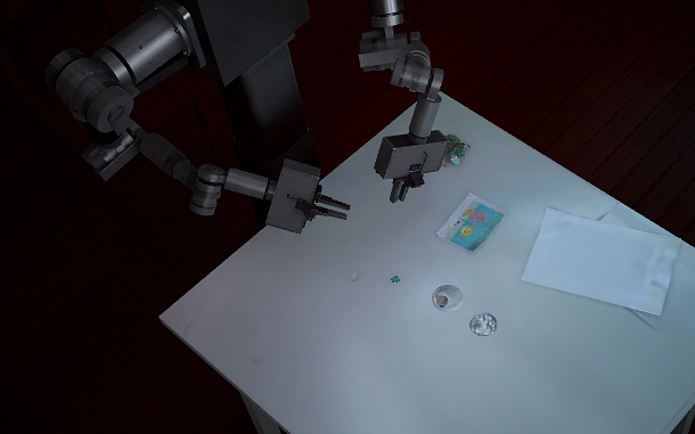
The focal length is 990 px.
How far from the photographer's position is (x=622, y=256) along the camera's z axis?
85.24 inches

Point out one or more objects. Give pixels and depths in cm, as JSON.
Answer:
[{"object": "printed cartoon picture sheet", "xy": [468, 224], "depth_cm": 226.9}, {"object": "round disc", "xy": [450, 301], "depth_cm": 215.1}, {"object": "plain white paper sheet", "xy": [604, 255], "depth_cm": 217.3}]

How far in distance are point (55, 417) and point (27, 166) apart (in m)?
1.043

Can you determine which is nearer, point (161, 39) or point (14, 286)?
point (161, 39)

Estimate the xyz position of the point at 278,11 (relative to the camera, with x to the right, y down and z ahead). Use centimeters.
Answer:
(-15.1, -45.0, 218.7)

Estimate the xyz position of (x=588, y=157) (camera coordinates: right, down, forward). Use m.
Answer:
(0.803, -0.198, 3.304)

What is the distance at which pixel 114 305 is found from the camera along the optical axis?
3181 mm

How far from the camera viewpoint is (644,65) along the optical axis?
11.567ft

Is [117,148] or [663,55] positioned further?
[663,55]

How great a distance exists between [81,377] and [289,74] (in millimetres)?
1266

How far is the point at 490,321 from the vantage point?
6.930 ft

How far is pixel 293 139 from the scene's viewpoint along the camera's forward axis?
2490mm

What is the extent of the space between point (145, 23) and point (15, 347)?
1506 mm

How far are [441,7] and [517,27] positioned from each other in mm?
317

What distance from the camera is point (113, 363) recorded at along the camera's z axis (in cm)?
305.0

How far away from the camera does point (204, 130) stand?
3247 mm

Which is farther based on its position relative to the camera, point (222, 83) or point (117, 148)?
point (117, 148)

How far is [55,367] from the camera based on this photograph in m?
3.069
